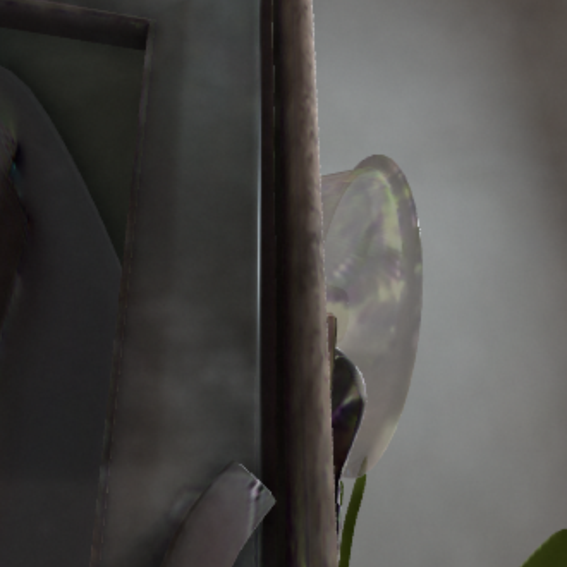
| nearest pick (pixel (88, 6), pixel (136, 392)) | Pixel (136, 392) |
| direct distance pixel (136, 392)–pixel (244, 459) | 4.2 cm |
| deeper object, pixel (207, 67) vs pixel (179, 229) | Pixel (207, 67) |
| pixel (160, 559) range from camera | 17.1 cm |
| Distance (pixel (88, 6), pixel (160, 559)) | 23.1 cm |
